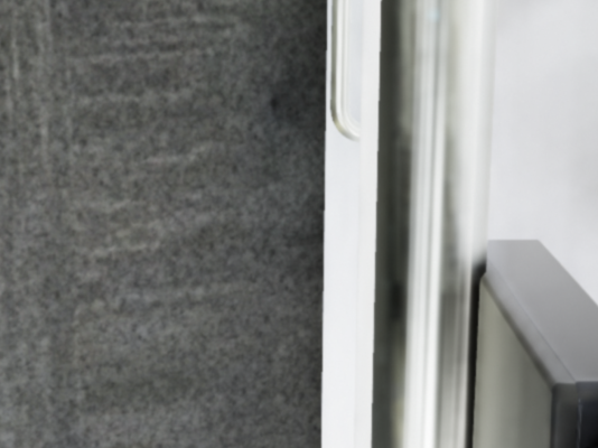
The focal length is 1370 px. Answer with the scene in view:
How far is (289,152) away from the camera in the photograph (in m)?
0.78

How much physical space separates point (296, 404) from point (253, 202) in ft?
0.42

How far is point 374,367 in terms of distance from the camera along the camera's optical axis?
10.1 cm

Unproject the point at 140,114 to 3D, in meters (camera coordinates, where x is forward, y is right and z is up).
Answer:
(0.736, -0.085, 0.059)

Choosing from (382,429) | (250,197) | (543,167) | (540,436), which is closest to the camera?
(540,436)

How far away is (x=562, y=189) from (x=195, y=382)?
66.4 cm

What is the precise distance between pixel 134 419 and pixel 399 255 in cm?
69.1

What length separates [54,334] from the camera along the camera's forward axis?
0.74 metres

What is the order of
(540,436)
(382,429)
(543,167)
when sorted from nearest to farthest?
1. (540,436)
2. (382,429)
3. (543,167)

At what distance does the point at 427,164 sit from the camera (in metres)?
0.09

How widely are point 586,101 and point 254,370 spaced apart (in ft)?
2.23

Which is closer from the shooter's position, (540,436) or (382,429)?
(540,436)

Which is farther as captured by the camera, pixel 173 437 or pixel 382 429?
pixel 173 437

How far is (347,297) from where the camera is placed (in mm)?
644

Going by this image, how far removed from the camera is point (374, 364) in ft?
0.33

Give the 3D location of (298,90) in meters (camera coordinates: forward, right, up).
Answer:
(0.771, 0.000, 0.075)

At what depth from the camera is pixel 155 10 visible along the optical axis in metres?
0.73

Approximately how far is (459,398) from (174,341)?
680 millimetres

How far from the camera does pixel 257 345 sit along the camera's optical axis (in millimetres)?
793

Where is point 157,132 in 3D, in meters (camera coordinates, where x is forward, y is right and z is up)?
(0.742, -0.077, 0.049)

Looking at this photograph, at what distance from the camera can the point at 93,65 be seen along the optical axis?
72.0 centimetres
